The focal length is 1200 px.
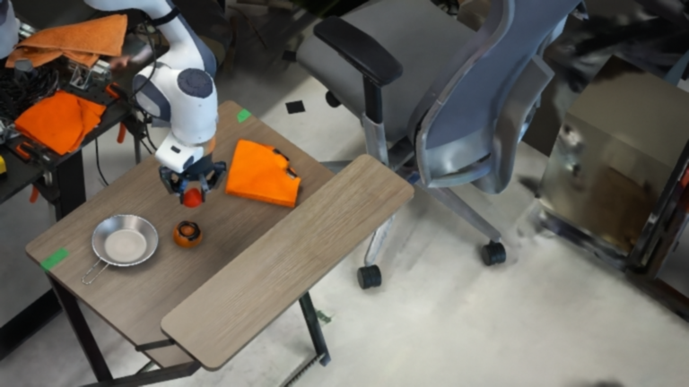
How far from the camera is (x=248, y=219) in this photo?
8.637 feet

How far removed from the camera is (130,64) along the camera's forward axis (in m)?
2.89

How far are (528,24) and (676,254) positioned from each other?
1235mm

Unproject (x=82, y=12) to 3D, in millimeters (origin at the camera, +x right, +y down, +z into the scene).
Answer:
(-650, -448, 2983)

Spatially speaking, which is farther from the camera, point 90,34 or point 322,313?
point 322,313

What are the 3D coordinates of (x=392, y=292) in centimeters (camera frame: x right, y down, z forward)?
(13.5, 27.9, 339.0)

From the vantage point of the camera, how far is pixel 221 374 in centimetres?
317.5

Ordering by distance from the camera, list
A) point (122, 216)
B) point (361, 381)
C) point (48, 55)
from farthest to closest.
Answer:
point (361, 381) > point (48, 55) > point (122, 216)

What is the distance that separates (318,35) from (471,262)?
2.999 feet

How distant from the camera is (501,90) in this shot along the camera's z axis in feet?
10.05

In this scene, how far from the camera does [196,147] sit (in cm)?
236.3

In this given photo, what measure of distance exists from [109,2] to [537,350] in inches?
64.81

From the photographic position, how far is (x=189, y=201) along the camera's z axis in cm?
253.0

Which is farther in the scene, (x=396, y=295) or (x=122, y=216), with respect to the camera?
(x=396, y=295)

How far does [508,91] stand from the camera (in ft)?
10.26

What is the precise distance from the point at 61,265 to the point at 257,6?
180.0 centimetres

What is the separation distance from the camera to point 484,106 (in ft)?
10.05

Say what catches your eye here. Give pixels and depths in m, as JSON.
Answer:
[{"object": "grey office chair", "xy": [484, 99], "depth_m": 3.034}, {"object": "clamp", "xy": [48, 167], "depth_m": 2.615}, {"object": "orange cloth", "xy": [261, 171], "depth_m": 2.699}, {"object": "large orange towel", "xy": [86, 44], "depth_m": 2.813}, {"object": "coiled black cable", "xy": [11, 90], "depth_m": 2.704}, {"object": "metal pan", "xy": [118, 249], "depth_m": 2.538}]
